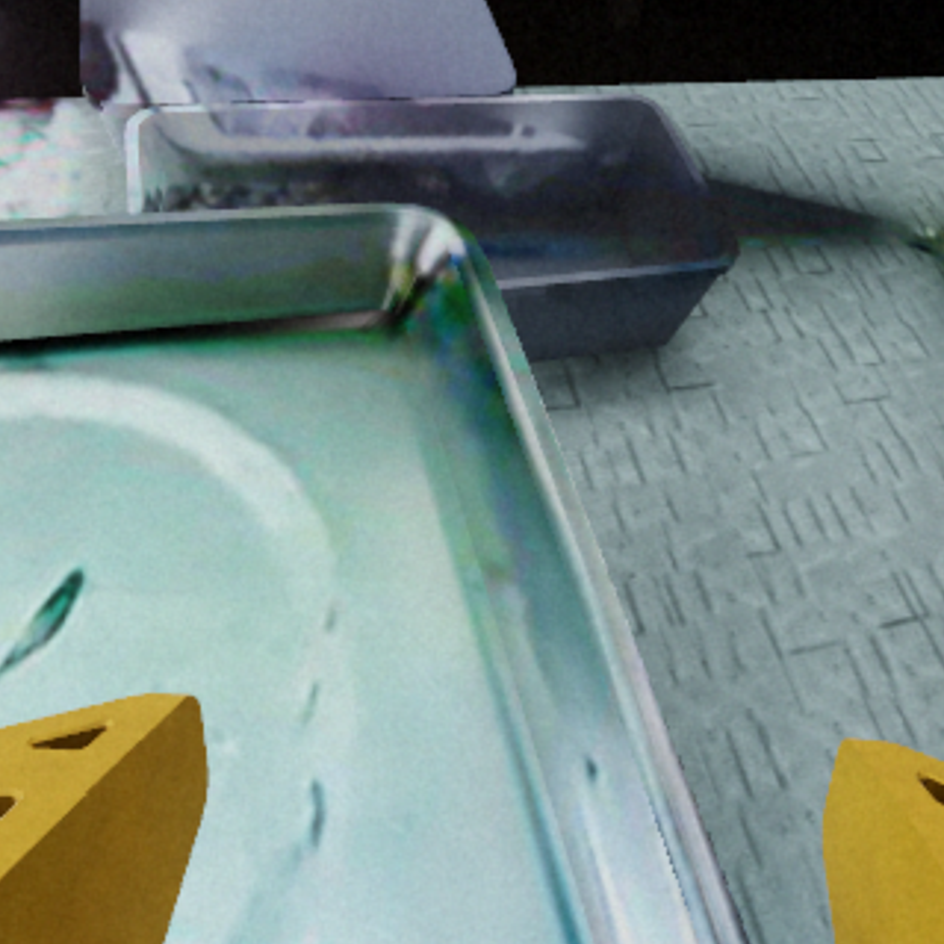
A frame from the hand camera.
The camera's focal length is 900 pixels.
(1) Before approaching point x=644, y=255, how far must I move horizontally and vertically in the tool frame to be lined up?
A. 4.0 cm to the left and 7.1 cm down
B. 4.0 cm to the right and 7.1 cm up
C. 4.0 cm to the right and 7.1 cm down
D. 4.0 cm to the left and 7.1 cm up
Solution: C
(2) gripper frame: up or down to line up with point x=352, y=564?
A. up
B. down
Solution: B
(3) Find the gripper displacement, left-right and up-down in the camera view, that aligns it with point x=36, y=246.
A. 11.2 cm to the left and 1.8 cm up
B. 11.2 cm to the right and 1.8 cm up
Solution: A
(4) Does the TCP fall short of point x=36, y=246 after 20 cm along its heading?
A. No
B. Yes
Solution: A
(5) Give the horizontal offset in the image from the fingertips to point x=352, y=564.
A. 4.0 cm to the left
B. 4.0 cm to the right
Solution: A
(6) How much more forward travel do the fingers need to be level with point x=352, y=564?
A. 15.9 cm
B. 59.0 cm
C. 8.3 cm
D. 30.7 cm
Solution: C
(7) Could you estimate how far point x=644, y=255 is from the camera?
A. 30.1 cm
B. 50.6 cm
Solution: B
